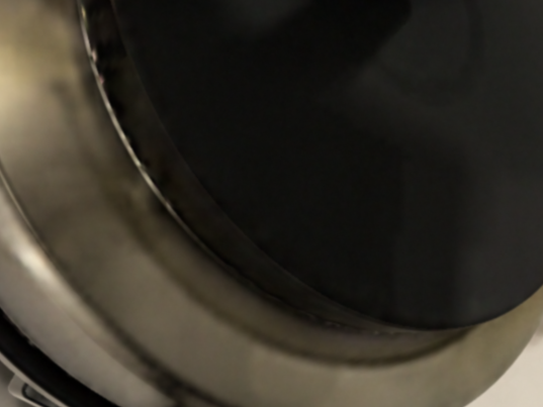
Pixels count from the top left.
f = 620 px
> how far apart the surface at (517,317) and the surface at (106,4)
3.4 inches
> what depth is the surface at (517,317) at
4.3 inches
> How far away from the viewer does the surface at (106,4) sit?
2.6 inches
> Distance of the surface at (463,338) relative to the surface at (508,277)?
0.5 inches
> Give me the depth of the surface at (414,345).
3.7 inches
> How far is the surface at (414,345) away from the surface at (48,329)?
2.1 inches
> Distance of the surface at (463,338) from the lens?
3.9 inches
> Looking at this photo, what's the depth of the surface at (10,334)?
3.4 inches
